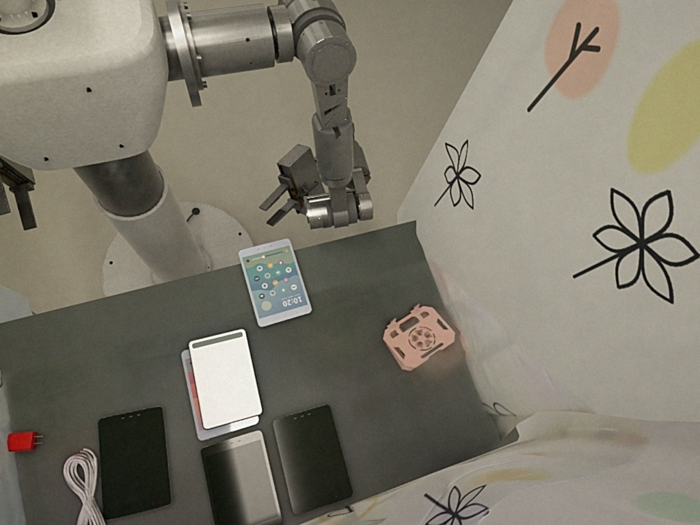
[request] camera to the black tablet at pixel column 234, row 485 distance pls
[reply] ~1013mm
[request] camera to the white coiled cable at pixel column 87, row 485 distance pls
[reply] ~975mm
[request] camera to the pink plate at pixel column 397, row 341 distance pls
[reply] ~1129mm
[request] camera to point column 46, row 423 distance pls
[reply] ~1005mm
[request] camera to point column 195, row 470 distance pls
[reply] ~1017mm
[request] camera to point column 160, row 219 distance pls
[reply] ~1093mm
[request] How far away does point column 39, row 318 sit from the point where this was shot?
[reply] ~1069mm
